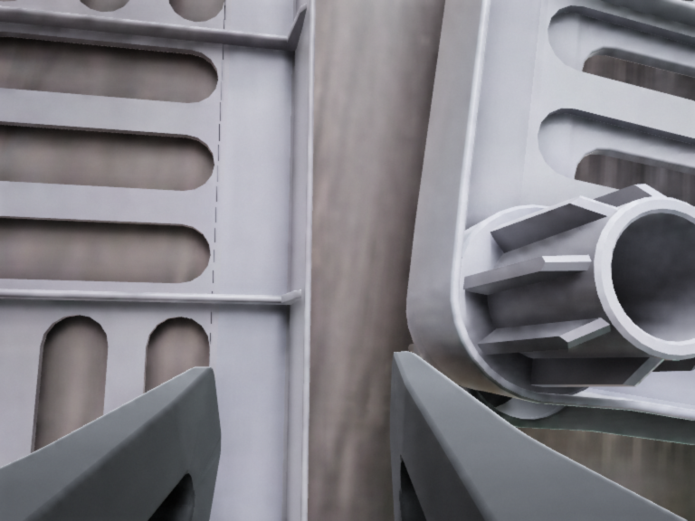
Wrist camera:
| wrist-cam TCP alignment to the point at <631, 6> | Right 2 in, up 2 in |
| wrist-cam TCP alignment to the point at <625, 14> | Right 2 in, up 2 in |
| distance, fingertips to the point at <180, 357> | 2 in |
